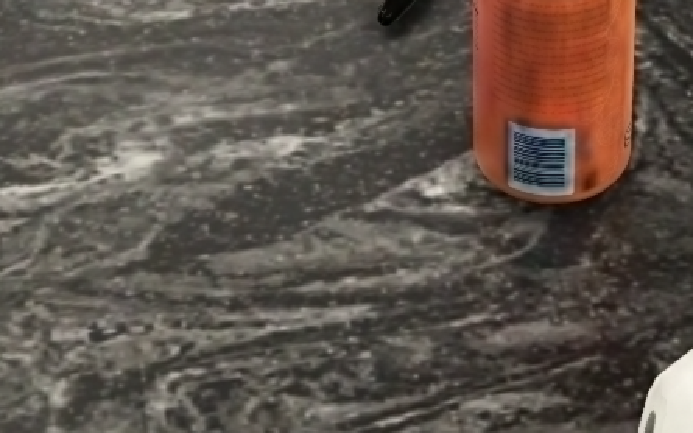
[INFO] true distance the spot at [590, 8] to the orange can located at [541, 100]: 0.05 metres
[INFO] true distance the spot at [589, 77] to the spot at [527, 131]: 0.04 metres
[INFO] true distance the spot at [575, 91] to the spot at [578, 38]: 0.03 metres
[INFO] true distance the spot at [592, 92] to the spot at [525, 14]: 0.05 metres
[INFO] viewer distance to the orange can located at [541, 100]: 1.26 metres
